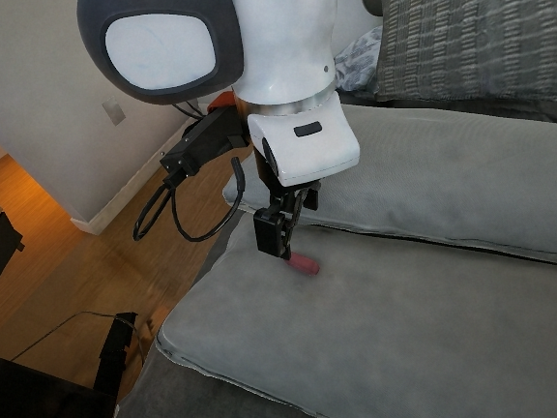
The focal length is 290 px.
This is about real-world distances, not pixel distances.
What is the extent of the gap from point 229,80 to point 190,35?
0.127ft

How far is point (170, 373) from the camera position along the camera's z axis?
54.5 cm

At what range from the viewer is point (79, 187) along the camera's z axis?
4.453 feet

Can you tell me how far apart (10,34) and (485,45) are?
1525 mm

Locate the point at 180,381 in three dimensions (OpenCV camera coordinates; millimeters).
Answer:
(-179, 313, 522)

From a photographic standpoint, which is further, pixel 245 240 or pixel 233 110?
pixel 245 240

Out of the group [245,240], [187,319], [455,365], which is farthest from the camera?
[245,240]

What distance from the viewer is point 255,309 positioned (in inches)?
16.43

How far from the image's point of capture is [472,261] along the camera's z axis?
46.2 centimetres

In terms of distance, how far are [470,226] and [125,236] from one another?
58.62 inches

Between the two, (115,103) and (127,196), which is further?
(127,196)

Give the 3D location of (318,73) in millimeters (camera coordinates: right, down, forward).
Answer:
(29, -100, 220)

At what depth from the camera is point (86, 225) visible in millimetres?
1441

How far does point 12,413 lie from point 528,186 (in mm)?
975

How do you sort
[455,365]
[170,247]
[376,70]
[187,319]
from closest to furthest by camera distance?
1. [455,365]
2. [187,319]
3. [376,70]
4. [170,247]

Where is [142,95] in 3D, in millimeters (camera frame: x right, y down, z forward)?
(-97, -80, 203)

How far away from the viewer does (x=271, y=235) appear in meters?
0.308

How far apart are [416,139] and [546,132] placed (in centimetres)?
21.9

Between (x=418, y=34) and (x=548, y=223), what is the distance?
2.190 ft

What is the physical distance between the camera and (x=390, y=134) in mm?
504

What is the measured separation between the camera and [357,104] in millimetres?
1090

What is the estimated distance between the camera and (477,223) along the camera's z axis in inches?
17.73
